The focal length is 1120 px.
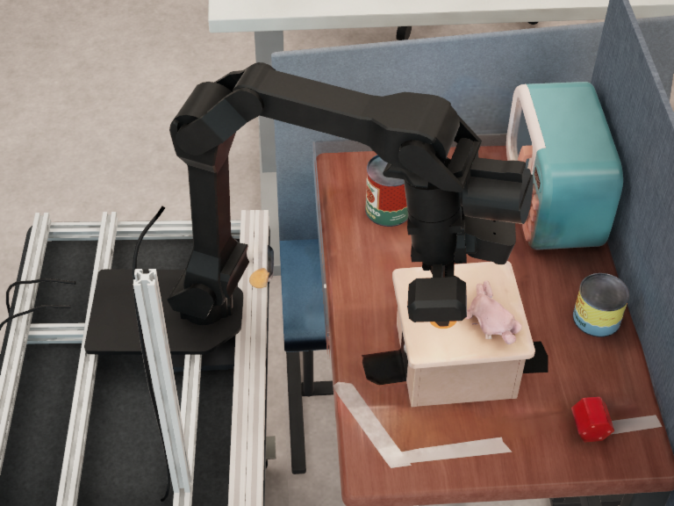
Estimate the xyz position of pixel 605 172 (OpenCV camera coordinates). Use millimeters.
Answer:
(355, -106, 1484)

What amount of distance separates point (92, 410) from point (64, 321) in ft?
0.510

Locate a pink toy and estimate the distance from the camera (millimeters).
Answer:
[487, 306], 1343 millimeters

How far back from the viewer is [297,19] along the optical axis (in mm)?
1887

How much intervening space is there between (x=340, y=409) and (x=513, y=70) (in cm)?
63.1

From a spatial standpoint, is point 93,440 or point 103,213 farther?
point 103,213

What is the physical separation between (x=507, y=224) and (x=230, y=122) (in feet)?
1.048

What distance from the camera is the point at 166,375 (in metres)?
1.136

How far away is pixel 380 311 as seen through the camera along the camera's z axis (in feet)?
4.963

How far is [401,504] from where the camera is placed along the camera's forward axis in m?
1.336

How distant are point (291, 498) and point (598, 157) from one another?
93.6 cm

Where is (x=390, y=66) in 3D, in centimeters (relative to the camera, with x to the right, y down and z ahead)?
(8.1, -28.1, 168.9)

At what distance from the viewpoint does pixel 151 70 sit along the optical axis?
291.6 cm

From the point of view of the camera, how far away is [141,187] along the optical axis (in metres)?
2.628

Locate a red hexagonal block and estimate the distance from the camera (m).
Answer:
[598, 418], 1.353 m

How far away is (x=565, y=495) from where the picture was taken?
52.98 inches

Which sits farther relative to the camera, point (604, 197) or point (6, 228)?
point (6, 228)

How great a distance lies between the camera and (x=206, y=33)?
3.022m

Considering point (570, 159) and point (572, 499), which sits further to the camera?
point (572, 499)
